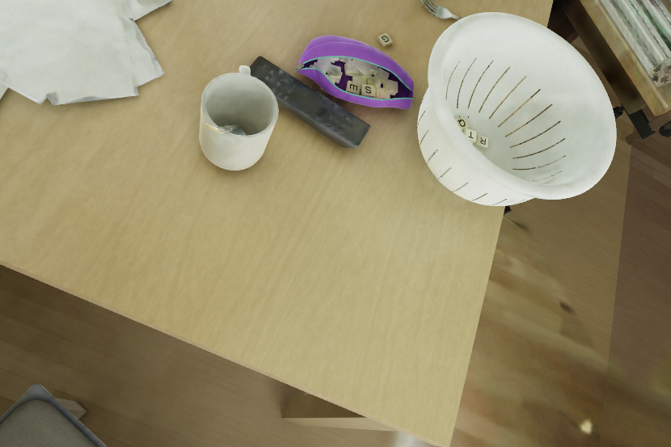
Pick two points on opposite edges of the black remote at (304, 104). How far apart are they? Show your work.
Real span: about 4.7 cm
Edges: (296, 117), (314, 89)
Span in pixels = sqrt((314 - 296)^2 + (117 - 89)^2) = 33 px
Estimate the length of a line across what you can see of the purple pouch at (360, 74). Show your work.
Real span: about 17.3 cm
Edges: (304, 49), (413, 98)
Span in pixels = sqrt((413 - 304)^2 + (98 - 49)^2) = 120 px
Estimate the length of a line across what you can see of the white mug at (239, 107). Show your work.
Real span: about 11.4 cm
Edges: (216, 165), (252, 76)
Span in pixels = sqrt((252 - 216)^2 + (165 - 76)^2) = 96 px
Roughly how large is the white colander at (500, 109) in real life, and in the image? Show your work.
Real span: about 25.2 cm
Edges: (419, 109), (612, 109)
Span in pixels = 612 - 419 = 193 px
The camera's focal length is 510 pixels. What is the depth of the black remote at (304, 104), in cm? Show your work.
Distance = focal length * real span / span in pixels = 510 * 4.7 / 33 = 72.6 cm
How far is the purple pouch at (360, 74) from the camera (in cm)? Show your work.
Distance = focal length * real span / span in pixels = 510 * 17.3 / 120 = 73.5 cm
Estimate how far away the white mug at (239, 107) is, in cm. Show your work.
Distance = focal length * real span / span in pixels = 510 * 11.4 / 96 = 60.6 cm
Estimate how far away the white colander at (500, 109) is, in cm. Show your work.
Distance = focal length * real span / span in pixels = 510 * 25.2 / 193 = 66.6 cm
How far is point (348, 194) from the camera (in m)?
0.676
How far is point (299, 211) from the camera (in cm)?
64.5
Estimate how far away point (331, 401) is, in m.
0.599
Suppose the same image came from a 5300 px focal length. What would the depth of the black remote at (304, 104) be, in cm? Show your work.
Distance = focal length * real span / span in pixels = 5300 * 4.7 / 33 = 754.8 cm
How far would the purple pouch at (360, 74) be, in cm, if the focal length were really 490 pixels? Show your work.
Distance = focal length * real span / span in pixels = 490 * 17.3 / 120 = 70.6 cm
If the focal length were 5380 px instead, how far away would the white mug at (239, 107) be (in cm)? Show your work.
Distance = focal length * real span / span in pixels = 5380 * 11.4 / 96 = 638.9 cm
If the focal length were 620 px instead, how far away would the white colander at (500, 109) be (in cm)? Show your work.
Distance = focal length * real span / span in pixels = 620 * 25.2 / 193 = 81.0 cm
